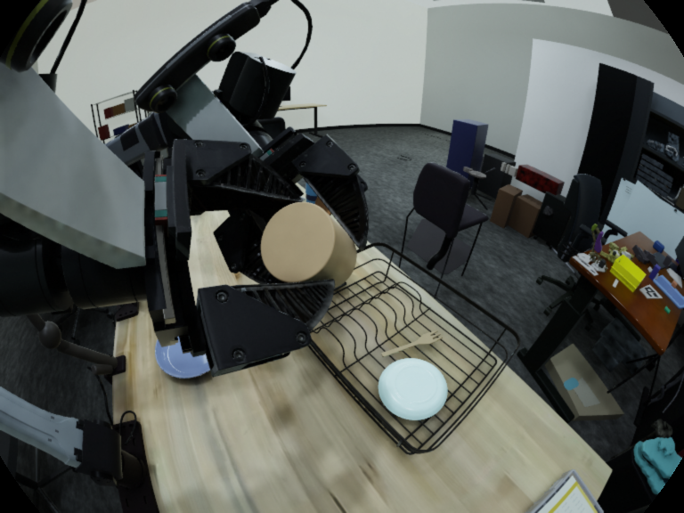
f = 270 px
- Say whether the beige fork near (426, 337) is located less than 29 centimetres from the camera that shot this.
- Nope.
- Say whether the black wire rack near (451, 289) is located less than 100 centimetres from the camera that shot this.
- Yep.
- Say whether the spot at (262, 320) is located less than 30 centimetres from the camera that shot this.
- Yep.
